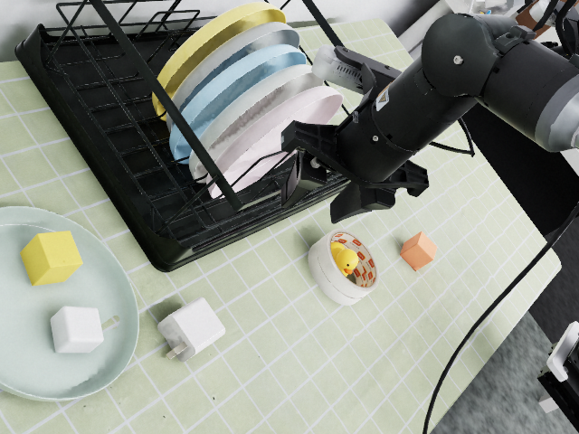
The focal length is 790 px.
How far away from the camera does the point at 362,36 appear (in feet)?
4.781

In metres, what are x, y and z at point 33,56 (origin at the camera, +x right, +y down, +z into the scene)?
(-0.270, -0.169, 0.823)

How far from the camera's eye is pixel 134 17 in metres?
1.017

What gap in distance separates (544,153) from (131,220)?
1304mm

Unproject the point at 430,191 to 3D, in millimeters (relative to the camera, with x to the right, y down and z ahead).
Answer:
(233, -43, 1305)

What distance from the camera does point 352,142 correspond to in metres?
0.655

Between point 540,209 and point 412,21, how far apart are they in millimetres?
576

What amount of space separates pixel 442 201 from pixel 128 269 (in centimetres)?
68.6

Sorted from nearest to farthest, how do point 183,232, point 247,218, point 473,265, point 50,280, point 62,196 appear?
point 50,280, point 62,196, point 183,232, point 247,218, point 473,265

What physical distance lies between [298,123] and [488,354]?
632 mm

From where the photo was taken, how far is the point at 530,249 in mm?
1450

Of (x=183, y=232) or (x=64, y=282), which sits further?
(x=183, y=232)

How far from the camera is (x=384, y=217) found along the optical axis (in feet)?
3.813

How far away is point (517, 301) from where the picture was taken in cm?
130.4

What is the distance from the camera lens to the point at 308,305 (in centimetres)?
93.5

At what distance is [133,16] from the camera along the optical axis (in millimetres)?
1013

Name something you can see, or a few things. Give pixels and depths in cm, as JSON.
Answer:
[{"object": "white tape roll", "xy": [370, 259], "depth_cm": 101.4}, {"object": "black dish rack", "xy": [204, 154], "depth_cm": 74.6}, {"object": "orange cube", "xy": [423, 251], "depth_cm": 111.7}, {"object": "yellow cube", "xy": [42, 268], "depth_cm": 67.4}, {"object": "white cube", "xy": [80, 322], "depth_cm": 66.6}]

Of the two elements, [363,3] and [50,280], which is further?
[363,3]
